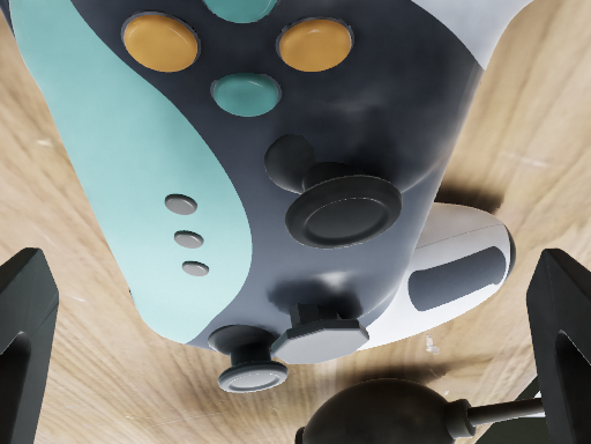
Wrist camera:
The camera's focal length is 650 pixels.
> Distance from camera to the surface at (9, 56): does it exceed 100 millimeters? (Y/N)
Y
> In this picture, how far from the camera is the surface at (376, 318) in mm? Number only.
160
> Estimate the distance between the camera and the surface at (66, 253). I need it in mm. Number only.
222
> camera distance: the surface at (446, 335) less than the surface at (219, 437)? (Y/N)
Y
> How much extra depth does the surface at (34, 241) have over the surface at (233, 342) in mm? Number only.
58
